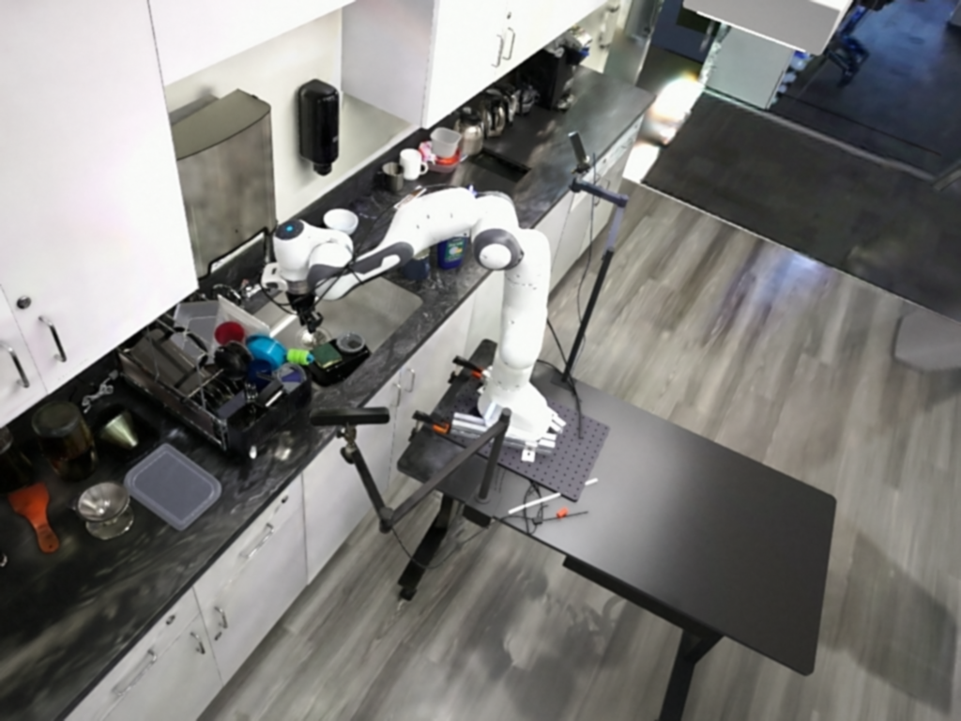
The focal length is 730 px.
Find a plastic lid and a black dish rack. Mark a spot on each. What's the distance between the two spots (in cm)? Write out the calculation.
Plastic lid: at (163, 486), depth ≈ 182.0 cm
Black dish rack: at (150, 386), depth ≈ 189.7 cm
Gap in the image plane ≈ 25.7 cm
Depth gap = 189.7 - 182.0 = 7.7 cm
Straight-line distance = √(gap in the image plane² + depth gap²) = √(25.7² + 7.7²) = 26.8 cm
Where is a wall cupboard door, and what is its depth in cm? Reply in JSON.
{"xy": [457, 55], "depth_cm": 223.6}
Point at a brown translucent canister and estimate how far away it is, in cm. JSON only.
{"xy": [63, 470], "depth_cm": 174.2}
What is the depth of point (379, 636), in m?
2.523
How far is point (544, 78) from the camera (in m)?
3.348
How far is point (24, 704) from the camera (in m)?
1.454
